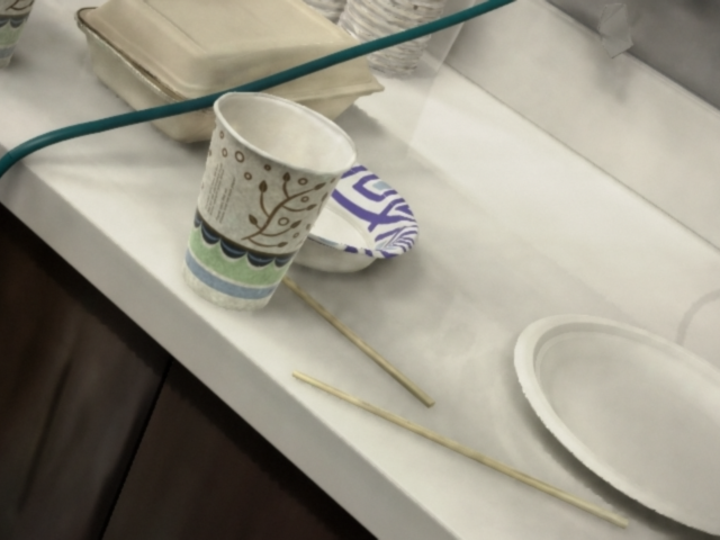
The distance separating the patterned paper cup seen at column 262, row 203 and the point at column 541, row 57 is roughly 60 cm.
The distance separating the white paper plate seen at column 614, row 424 and the wooden chopstick seen at column 451, row 444 is roughly 15 cm.
The distance separating the point at column 444, row 376 and the point at column 180, row 315 is roughly 18 cm.
The distance separating the point at column 686, row 320 and the point at column 623, row 117 is roughly 26 cm.
The distance separating the point at column 129, row 228 and the point at column 703, row 164 is roughly 60 cm.
Out of the point at column 686, row 320 and the point at column 129, row 228, the one further from the camera is the point at column 686, row 320.
The range from the camera to the wooden chopstick seen at column 451, row 444 is 82 cm.
